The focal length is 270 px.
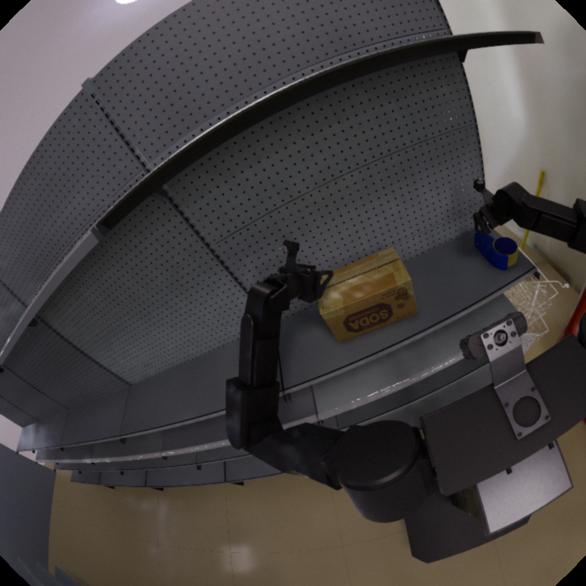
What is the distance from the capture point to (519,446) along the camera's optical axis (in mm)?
197

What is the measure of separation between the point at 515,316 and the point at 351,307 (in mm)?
461

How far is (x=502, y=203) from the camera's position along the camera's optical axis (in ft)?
1.584

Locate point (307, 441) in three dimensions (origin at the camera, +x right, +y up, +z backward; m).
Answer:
(0.024, -0.243, -0.397)

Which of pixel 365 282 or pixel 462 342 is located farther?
pixel 365 282

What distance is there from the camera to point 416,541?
0.756 meters

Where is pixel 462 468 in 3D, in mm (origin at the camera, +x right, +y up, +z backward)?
(194, -201, -220)

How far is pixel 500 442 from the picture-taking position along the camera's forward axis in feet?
0.702

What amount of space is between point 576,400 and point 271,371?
0.557m

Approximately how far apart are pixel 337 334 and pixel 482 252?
1.817 feet

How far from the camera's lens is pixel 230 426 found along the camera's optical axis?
0.557 meters

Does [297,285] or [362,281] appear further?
[362,281]

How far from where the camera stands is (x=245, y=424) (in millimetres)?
521

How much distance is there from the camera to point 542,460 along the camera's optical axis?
0.224 meters

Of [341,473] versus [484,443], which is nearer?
[484,443]

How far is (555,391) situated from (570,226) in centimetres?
42.4

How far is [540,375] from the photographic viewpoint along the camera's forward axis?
9.08 inches
